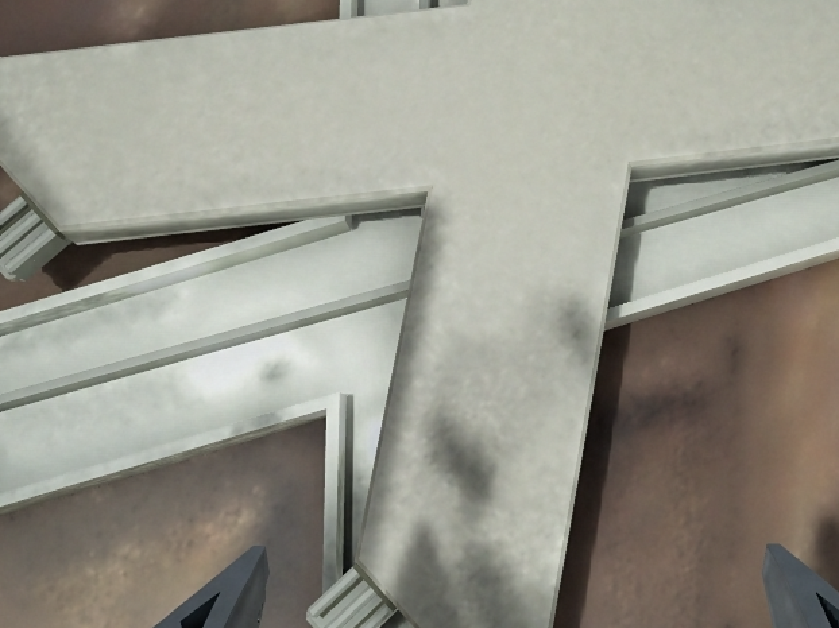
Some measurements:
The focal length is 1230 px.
Q1. How much do the fingers need to go left or right to get in line with point 645,119?
A1. 21 mm to the right

Q2. Where's point 145,313 relative to the claw, left or right?
A2. Left

Q3. distance camera point 645,119
A3. 201 mm

Q4. Along the gripper's forward direction, how far do the fingertips have left to point 145,313?
A4. 74 mm

